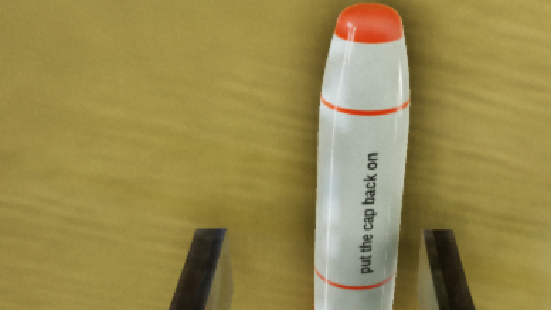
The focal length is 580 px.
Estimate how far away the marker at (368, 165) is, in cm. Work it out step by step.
Real span ≈ 2.0 cm
Endpoints: (317, 164), (405, 167)
Span in the image = √((405 - 317)² + (167 - 164)²) = 88 px
Distance from the camera = focal length × real span / span in the image = 580 × 2.0 / 88 = 13.2 cm
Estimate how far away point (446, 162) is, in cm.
14.5
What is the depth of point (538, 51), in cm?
12.8
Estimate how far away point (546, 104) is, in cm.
13.5
